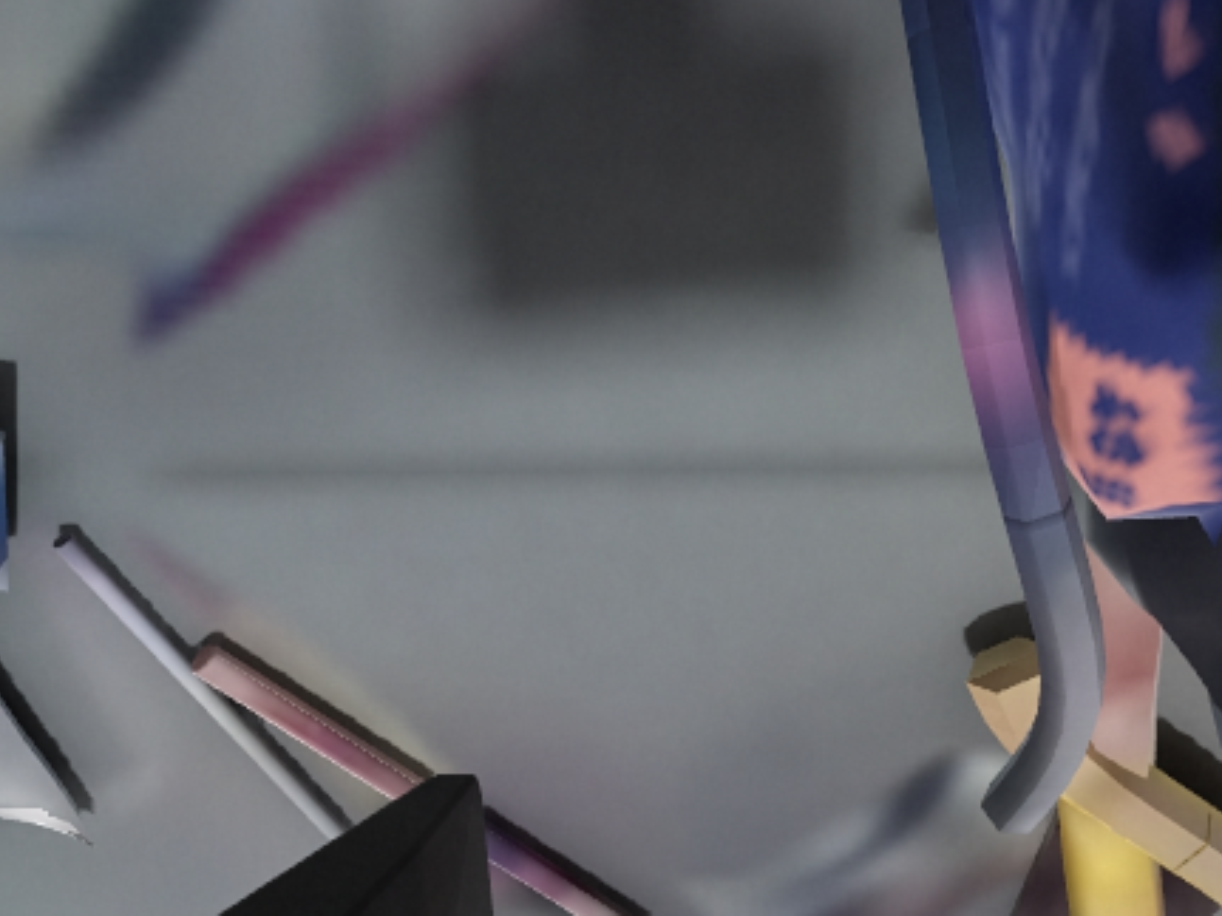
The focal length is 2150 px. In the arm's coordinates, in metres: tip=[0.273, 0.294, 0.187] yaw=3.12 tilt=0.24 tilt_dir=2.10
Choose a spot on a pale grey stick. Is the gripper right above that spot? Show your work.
Pale grey stick: pixel (160, 639)
Spot straight below the gripper: (751, 94)
Offset right in the picture ≈ -0.069 m
Offset up in the picture ≈ -0.062 m
Picture right, in the arm's axes = (cos(yaw), sin(yaw)) = (cos(3.12), sin(3.12)) = (-1.000, 0.022)
Picture up, in the arm's axes = (-sin(yaw), cos(yaw)) = (-0.022, -1.000)
Move = offset right × picture right + offset up × picture up = -0.069 × (-1.000, 0.022) + (-0.062) × (-0.022, -1.000) = (0.070, 0.060) m
Goal = tip + move = (0.273, 0.294) + (0.070, 0.060) = (0.343, 0.354) m
Length of the move = √(0.070² + 0.060²) = 0.092 m
Lined up (within 0.02 m)? 0.092 ≥ 0.02, so no
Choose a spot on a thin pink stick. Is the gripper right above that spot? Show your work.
Thin pink stick: pixel (259, 687)
Spot straight below the gripper: (751, 94)
Offset right in the picture ≈ -0.058 m
Offset up in the picture ≈ -0.070 m
Picture right, in the arm's axes = (cos(yaw), sin(yaw)) = (cos(3.12), sin(3.12)) = (-1.000, 0.022)
Picture up, in the arm's axes = (-sin(yaw), cos(yaw)) = (-0.022, -1.000)
Move = offset right × picture right + offset up × picture up = -0.058 × (-1.000, 0.022) + (-0.070) × (-0.022, -1.000) = (0.060, 0.069) m
Goal = tip + move = (0.273, 0.294) + (0.060, 0.069) = (0.333, 0.363) m
Length of the move = √(0.060² + 0.069²) = 0.091 m
Lined up (within 0.02 m)? 0.091 ≥ 0.02, so no
